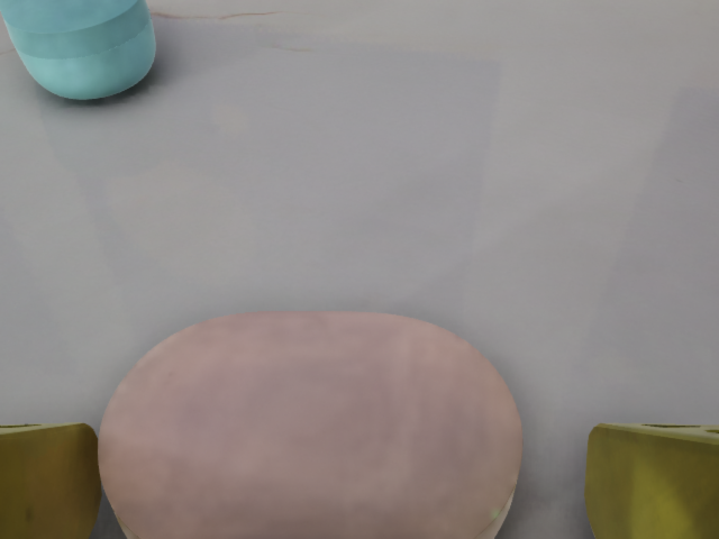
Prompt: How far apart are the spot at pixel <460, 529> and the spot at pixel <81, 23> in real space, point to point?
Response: About 16.7 cm

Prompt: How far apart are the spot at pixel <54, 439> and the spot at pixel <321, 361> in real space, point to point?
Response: About 3.7 cm

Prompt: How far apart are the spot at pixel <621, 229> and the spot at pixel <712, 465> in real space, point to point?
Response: About 10.7 cm

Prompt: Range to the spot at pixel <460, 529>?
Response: About 8.4 cm

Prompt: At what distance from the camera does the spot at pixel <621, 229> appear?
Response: About 16.4 cm

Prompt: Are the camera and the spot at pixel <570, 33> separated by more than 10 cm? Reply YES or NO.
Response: YES

